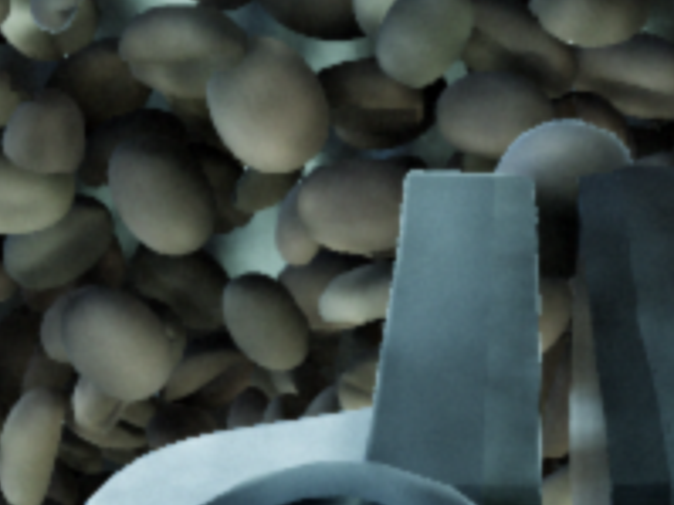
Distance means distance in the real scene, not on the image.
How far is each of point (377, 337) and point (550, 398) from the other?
1.5 centimetres

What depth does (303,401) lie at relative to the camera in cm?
14.4

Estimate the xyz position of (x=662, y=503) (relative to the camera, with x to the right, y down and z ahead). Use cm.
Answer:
(1.2, 1.0, 6.8)

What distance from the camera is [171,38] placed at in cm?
12.7

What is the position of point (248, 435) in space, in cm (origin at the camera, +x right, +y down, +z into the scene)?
(-0.4, 0.8, 8.0)

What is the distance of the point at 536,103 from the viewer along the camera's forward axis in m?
0.128

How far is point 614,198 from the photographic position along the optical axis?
95mm

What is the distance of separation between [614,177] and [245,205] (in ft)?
0.152

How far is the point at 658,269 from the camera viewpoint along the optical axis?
0.087 meters

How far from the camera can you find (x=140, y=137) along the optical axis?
0.135 metres

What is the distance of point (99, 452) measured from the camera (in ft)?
0.494

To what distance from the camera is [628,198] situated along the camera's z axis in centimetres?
9.5

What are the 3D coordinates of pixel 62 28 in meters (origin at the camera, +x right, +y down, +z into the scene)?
(-0.020, -0.016, 0.132)

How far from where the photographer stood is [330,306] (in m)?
0.134
